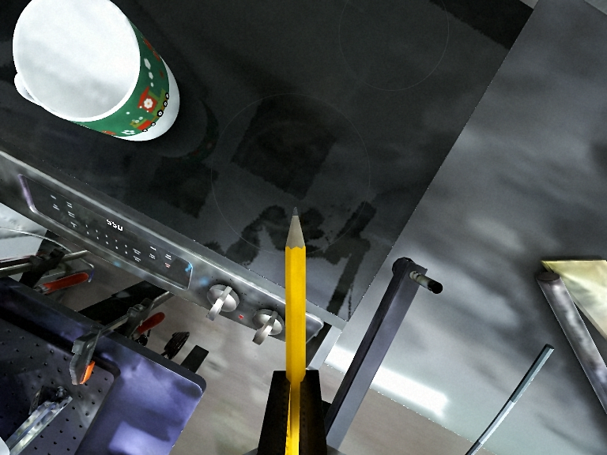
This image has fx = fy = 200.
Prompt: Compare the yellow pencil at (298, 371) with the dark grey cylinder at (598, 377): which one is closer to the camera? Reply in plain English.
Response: The nearer one is the yellow pencil.

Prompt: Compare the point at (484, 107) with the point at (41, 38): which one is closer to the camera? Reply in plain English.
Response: The nearer one is the point at (41, 38).

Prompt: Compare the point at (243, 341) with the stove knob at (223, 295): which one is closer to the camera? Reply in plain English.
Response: The nearer one is the stove knob at (223, 295).

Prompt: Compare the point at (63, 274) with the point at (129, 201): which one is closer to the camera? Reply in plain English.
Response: The nearer one is the point at (129, 201).

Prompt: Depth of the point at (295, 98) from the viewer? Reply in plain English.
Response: Depth: 27.7 centimetres.

